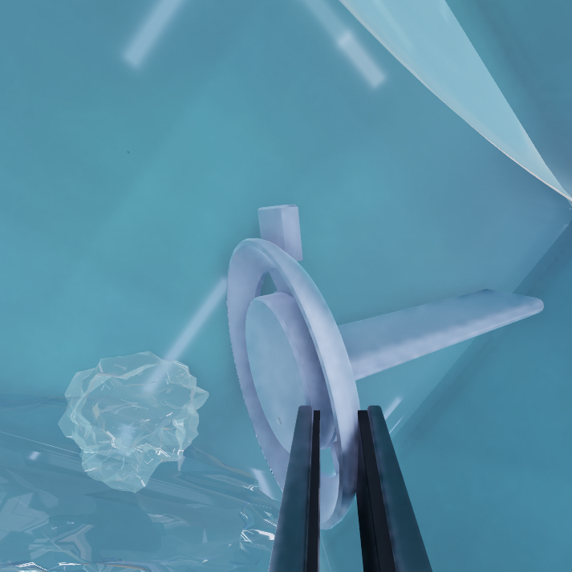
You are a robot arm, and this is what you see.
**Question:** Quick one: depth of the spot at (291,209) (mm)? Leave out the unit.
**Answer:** 125

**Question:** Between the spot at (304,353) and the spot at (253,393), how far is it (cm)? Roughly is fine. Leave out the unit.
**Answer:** 9

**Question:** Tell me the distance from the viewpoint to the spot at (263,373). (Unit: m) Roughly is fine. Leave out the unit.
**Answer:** 0.16

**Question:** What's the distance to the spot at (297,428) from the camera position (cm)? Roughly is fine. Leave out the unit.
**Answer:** 9

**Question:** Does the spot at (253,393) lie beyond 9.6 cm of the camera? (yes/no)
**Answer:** yes

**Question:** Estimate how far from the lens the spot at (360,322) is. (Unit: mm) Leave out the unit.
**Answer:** 182

